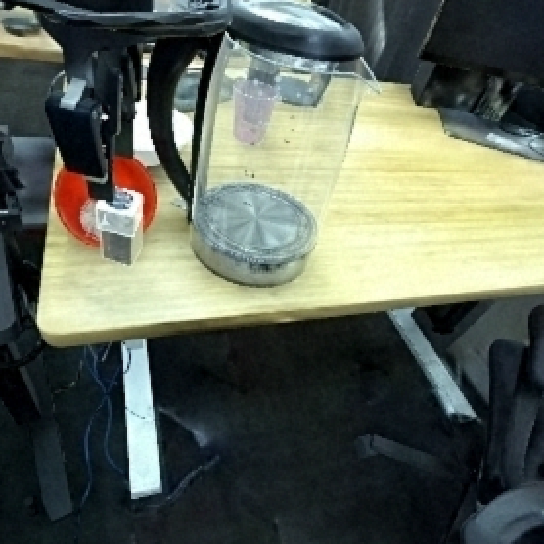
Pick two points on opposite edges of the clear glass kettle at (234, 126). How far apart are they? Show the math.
Actual size ≈ 21.4 cm
Edge pixels: (147, 89), (340, 171)
Size in the image = √((340 - 147)² + (171 - 89)²) = 210 px
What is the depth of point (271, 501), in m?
1.011
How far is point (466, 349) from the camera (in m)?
1.382
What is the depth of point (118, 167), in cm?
43.3
